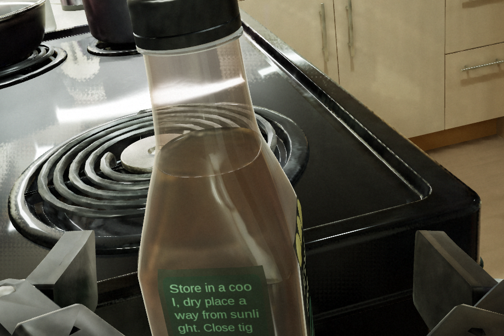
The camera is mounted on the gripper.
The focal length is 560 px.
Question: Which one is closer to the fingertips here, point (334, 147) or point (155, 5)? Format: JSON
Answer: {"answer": "point (155, 5)"}

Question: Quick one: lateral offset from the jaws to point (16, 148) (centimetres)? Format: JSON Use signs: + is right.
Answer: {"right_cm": -20.6}

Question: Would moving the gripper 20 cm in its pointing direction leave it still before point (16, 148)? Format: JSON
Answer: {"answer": true}

